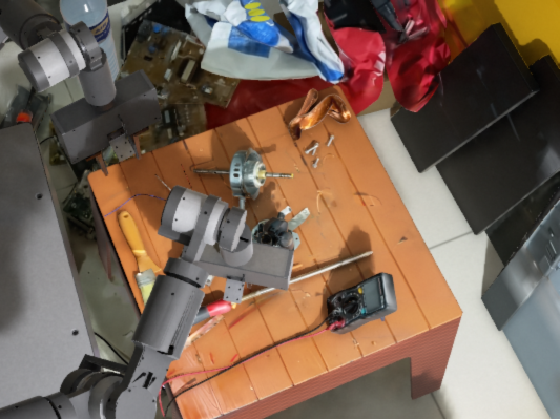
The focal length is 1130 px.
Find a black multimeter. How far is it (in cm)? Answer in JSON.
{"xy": [359, 308], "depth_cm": 170.5}
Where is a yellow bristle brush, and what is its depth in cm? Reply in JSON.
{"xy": [139, 252], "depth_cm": 181.1}
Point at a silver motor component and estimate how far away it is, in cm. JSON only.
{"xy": [247, 185], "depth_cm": 182.3}
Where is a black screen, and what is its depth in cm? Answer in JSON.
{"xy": [468, 86], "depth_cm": 196.0}
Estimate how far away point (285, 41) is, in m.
2.16
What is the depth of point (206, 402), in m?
1.71
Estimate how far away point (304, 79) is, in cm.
221.3
